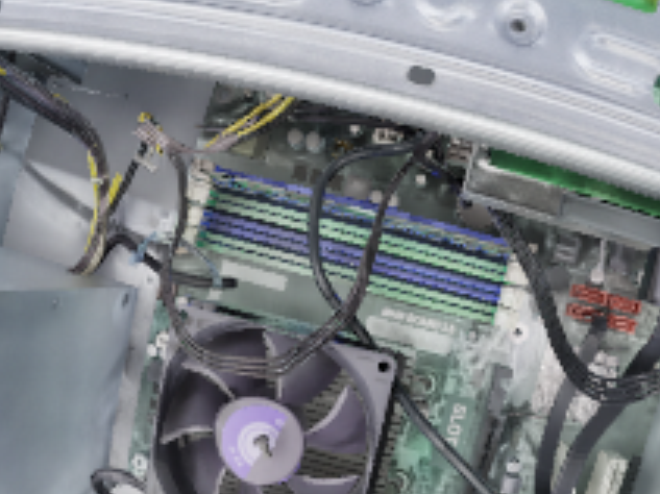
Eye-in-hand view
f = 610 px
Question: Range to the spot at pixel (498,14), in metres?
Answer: Maybe 0.137m.

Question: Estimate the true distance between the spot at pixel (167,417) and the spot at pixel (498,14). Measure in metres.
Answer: Close to 0.173m.

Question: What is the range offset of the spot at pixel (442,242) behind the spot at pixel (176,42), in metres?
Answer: The spot at pixel (442,242) is farther by 0.112m.

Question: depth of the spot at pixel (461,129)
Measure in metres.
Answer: 0.132m, roughly.

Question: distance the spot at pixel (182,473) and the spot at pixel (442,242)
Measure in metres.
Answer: ~0.143m

